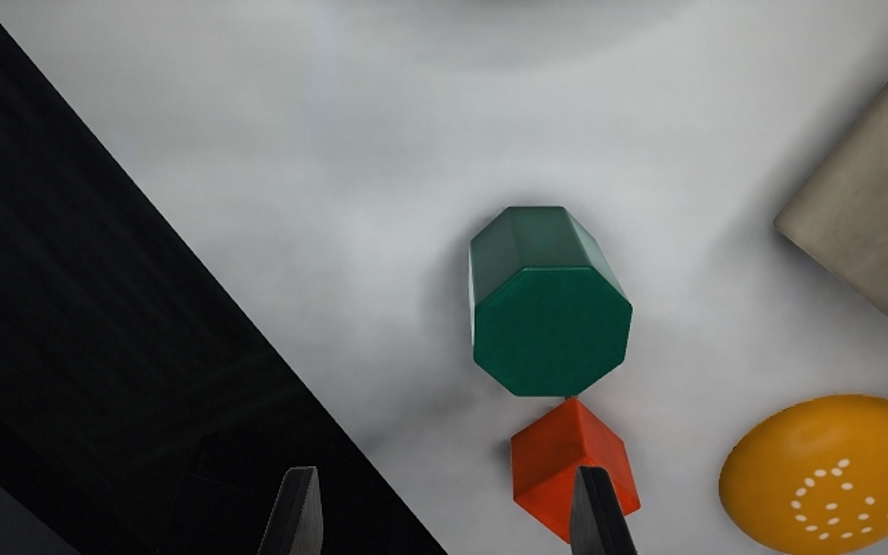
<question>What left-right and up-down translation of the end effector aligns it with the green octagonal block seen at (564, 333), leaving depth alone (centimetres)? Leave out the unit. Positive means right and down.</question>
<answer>2.8, -3.0</answer>
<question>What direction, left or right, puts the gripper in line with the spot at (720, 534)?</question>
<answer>right</answer>
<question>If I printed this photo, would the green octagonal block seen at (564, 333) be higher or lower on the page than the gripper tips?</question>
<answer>higher</answer>
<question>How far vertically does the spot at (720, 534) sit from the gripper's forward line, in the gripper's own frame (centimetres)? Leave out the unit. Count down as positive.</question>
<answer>8.4</answer>
